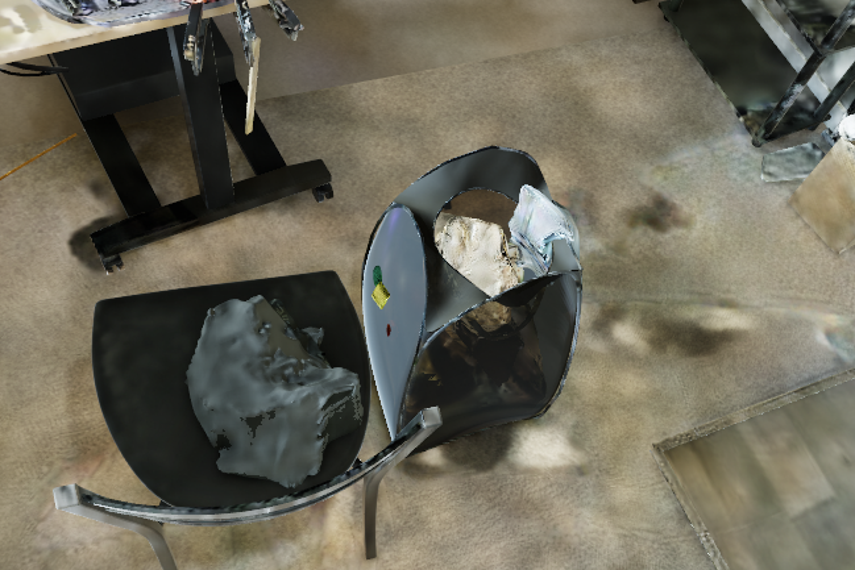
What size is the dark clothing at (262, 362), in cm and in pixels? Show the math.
True size ≈ 33.6 cm
Edge pixels: (235, 298), (311, 475)
Apparent size = √((311 - 235)² + (475 - 298)²) = 193 px
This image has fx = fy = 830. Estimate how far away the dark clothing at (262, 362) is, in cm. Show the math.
Depth = focal length × true size / apparent size = 830 × 33.6 / 193 = 144.5 cm
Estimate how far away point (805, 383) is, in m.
2.323
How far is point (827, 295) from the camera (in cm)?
246.2
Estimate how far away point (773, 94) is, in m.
2.678
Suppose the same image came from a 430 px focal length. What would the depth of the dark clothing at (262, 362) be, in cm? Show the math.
Depth = focal length × true size / apparent size = 430 × 33.6 / 193 = 74.9 cm
